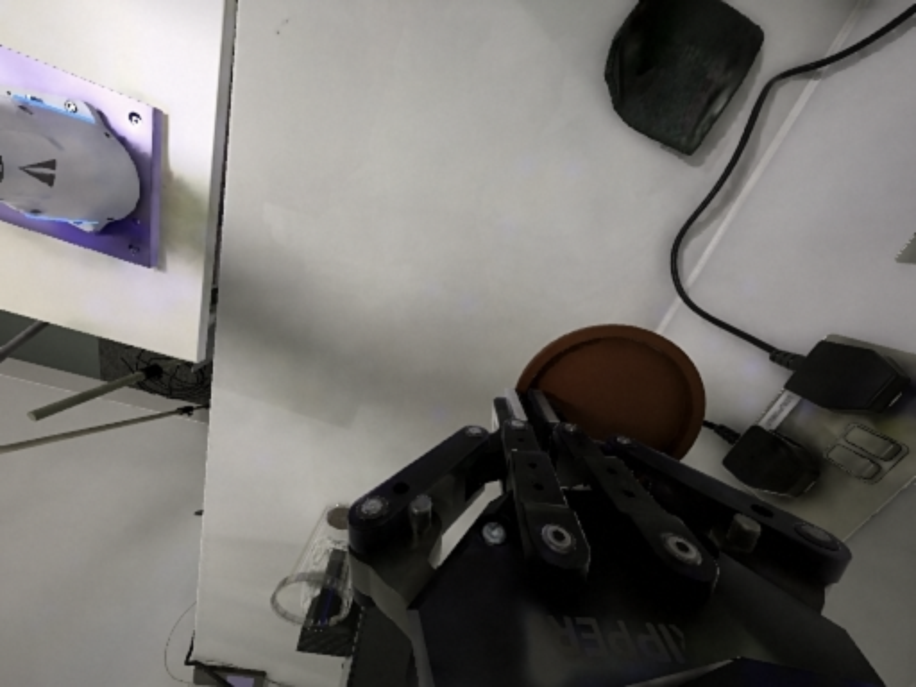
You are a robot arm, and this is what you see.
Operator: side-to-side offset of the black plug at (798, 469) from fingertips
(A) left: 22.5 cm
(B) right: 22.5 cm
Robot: (B) right: 22.5 cm
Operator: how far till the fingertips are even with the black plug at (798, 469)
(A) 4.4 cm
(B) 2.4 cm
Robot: (A) 4.4 cm
